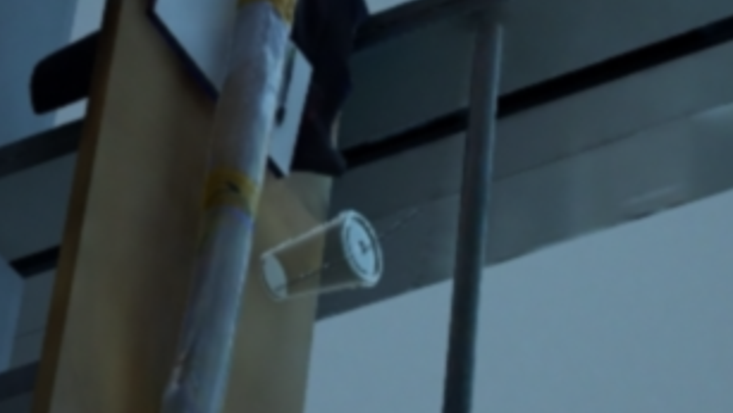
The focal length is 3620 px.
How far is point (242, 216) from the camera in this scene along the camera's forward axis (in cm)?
419.6

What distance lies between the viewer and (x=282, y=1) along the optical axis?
442.2 cm

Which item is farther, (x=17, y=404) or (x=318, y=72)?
(x=318, y=72)

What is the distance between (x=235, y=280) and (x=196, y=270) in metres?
0.045

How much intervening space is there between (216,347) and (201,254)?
14.0 centimetres

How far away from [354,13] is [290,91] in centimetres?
25.6

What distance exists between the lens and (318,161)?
4483 mm

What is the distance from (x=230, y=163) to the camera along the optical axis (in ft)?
13.886

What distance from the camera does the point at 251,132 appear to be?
427.0 cm

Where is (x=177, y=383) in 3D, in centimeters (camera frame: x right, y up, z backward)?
(-21.0, -19.6, -402.5)

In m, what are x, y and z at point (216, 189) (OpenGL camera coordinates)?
(-0.175, 0.019, -4.211)

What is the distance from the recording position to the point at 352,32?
4.705 m

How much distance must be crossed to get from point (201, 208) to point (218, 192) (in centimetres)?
3.0

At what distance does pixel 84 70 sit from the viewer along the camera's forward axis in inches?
196.69

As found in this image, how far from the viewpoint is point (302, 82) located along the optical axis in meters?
4.538
